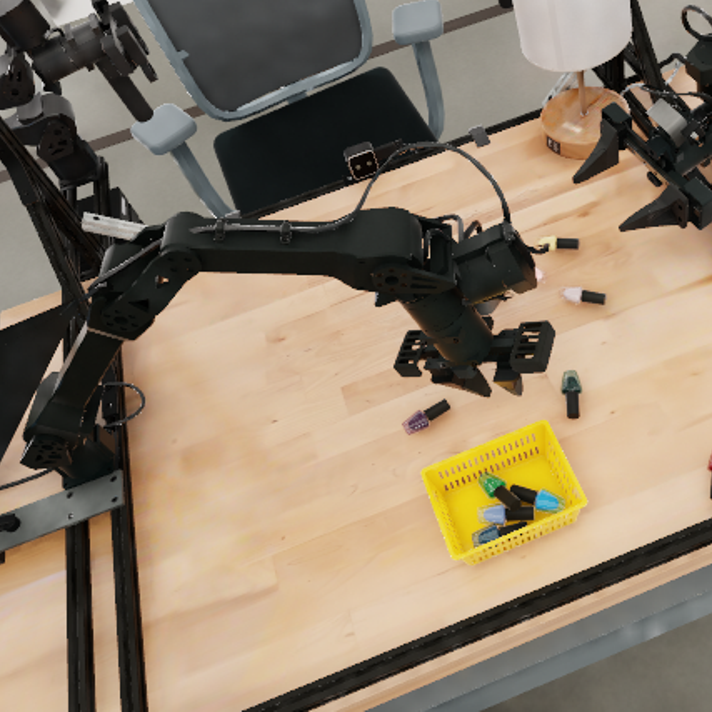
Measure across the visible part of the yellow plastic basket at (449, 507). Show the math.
Physical size ≈ 15.1 cm
Opposite edges: (438, 520), (570, 466)
Apparent size = √((570 - 438)² + (520 - 466)²) = 143 px
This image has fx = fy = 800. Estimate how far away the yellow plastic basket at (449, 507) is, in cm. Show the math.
Depth = focal length × physical size / apparent size = 800 × 15.1 / 143 = 84.5 cm
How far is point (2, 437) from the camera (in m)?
0.91
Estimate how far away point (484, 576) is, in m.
0.86
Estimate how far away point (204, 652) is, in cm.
85.7
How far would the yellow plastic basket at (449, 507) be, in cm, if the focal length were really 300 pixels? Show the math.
Depth = focal length × physical size / apparent size = 300 × 15.1 / 143 = 31.7 cm
